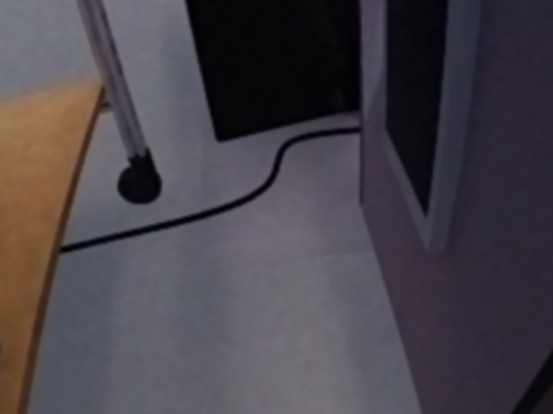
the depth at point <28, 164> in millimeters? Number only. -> 409
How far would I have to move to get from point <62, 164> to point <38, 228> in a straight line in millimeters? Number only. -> 74
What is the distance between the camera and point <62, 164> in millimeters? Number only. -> 402
